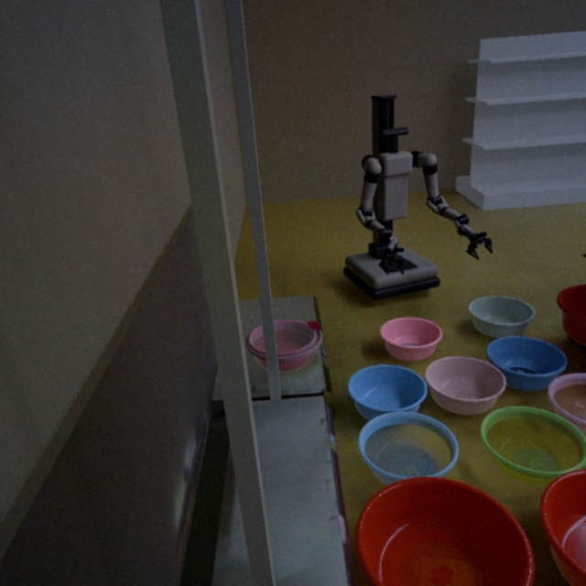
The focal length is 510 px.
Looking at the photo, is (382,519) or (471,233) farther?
(471,233)

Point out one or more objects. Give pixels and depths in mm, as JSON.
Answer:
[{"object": "pale green basin", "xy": [515, 312], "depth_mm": 2929}, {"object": "pale pink basin", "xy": [462, 383], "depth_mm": 2435}, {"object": "clear green basin", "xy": [536, 443], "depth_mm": 2041}, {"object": "clear blue basin", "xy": [389, 434], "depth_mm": 2094}, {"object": "light blue basin", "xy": [369, 391], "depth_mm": 2416}]

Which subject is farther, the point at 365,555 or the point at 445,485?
the point at 445,485

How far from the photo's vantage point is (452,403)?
2190 mm

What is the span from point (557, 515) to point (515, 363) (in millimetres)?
991

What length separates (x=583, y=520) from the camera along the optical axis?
1703 mm

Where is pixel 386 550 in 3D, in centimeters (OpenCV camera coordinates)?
(30.6, 84.2, 165.6)

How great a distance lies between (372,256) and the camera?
346.2 cm

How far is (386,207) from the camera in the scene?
3.148 meters

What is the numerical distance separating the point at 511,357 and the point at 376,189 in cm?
133.5

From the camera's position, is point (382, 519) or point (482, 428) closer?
point (382, 519)

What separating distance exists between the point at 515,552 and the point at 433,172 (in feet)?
7.082

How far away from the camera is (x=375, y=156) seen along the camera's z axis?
3181 millimetres

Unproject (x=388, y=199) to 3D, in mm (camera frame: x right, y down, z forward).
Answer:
(590, -579, 3129)

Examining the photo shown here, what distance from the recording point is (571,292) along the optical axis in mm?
2636

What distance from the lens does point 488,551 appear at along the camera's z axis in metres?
1.618

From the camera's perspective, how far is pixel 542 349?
2.492 m

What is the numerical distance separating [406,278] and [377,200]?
0.544 meters
